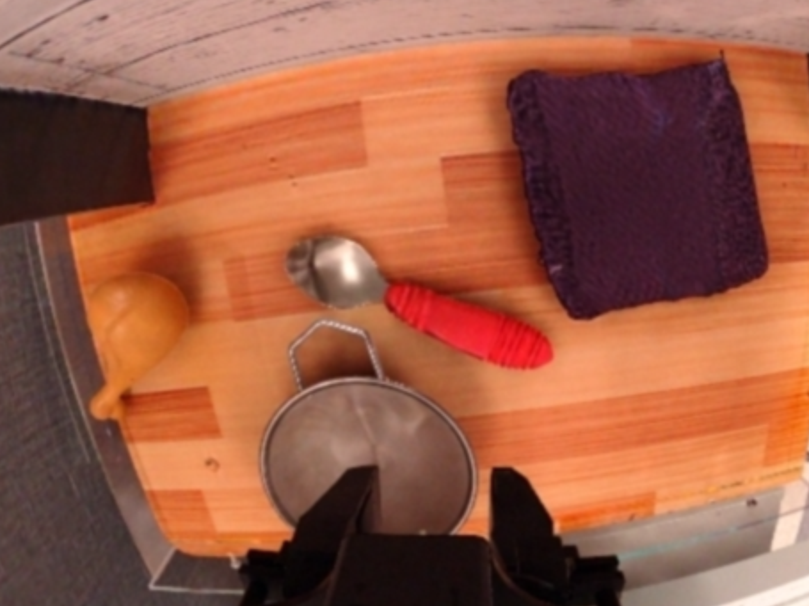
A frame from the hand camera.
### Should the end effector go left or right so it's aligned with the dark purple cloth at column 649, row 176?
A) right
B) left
A

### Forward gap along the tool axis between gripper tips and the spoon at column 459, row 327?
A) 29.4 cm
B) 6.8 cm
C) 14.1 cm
B

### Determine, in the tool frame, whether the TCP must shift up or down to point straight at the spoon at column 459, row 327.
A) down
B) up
B

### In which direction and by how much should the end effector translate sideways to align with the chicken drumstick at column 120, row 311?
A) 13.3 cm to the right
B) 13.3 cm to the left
B

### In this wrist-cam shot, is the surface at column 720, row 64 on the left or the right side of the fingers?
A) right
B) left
A

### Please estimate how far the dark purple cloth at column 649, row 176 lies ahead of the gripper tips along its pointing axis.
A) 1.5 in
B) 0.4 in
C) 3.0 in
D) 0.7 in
C

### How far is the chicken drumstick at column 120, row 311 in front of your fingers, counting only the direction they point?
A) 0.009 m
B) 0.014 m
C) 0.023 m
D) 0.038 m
D

